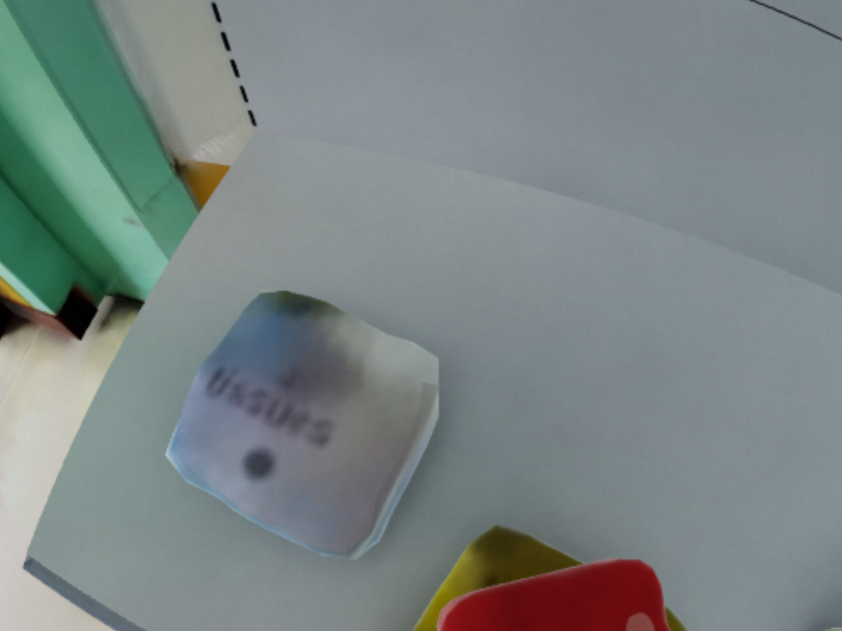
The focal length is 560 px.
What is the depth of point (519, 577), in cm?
20.2
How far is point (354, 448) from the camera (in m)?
0.226
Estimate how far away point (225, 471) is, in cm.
22.4
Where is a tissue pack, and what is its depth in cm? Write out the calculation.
Position in the image: (318, 402)
Opposite edges: (200, 366), (413, 472)
Size in the image = √((413 - 200)² + (472 - 366)²) = 238 px
Actual size ≈ 10.9 cm
Depth = focal length · actual size / size in the image = 560 · 10.9 / 238 = 25.6 cm
